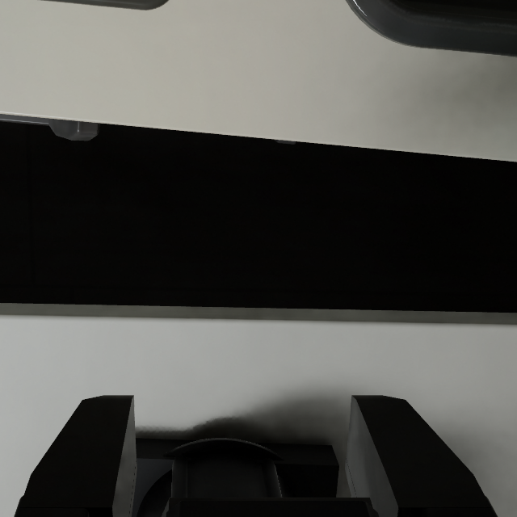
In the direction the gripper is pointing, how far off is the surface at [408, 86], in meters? 0.129
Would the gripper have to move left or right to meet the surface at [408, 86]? right
